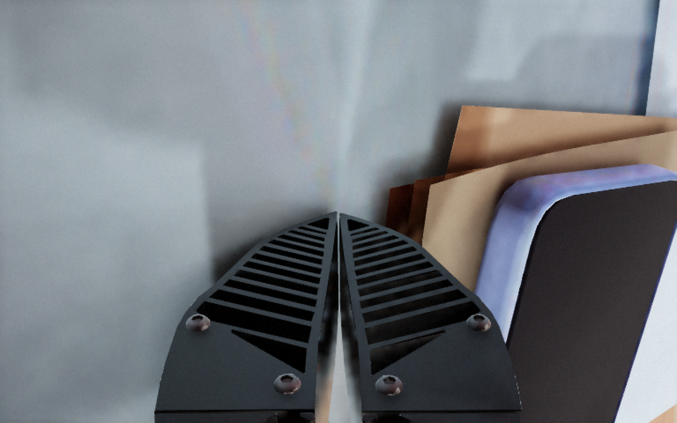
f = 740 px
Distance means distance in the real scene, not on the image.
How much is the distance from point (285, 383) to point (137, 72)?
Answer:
2 in
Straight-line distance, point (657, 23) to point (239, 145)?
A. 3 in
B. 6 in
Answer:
B
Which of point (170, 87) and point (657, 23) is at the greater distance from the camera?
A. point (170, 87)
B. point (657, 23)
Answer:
B
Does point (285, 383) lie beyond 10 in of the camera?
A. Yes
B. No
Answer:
B
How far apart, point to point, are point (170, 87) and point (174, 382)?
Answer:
2 in
